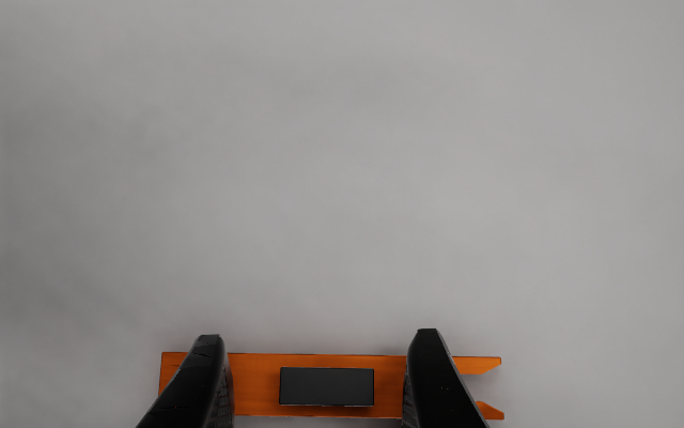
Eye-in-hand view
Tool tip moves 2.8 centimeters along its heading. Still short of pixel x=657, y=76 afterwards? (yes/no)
Yes.

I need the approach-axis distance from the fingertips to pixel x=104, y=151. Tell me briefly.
5 centimeters along the approach axis.

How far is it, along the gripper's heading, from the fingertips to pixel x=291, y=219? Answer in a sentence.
Pixel x=291, y=219 is 4 centimeters ahead.

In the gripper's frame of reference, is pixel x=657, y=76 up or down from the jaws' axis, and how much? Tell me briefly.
Target offset 4 centimeters up.

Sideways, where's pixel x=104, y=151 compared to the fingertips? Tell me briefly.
For pixel x=104, y=151: 5 centimeters left.

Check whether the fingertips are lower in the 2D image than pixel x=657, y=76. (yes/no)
Yes.

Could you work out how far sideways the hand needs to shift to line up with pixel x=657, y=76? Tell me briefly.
Roughly 8 centimeters right.

